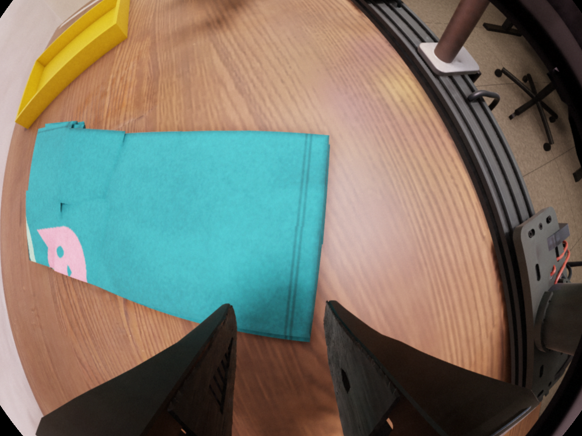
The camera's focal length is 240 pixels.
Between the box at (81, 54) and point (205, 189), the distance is 37.1 cm.
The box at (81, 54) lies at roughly 22.4 cm from the camera.
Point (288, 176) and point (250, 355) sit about 15.0 cm from each other.
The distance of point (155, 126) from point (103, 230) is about 12.0 cm.
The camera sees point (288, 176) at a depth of 18.7 cm.
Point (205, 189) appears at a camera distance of 19.1 cm.
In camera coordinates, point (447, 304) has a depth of 17.1 cm.
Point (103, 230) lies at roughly 19.0 cm from the camera.
